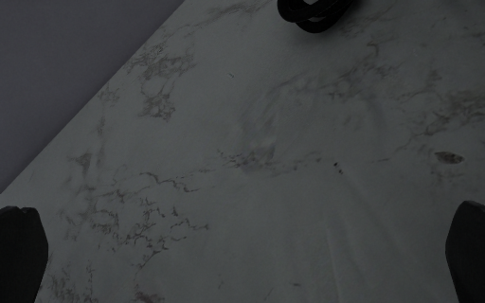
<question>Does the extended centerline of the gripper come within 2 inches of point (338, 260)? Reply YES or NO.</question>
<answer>NO</answer>
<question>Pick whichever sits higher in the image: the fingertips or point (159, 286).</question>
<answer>the fingertips</answer>
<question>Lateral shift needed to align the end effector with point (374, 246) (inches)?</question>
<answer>right: 2 inches</answer>
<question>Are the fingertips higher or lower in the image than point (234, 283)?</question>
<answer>higher</answer>
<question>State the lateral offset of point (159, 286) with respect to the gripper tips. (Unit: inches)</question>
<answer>left: 2 inches</answer>
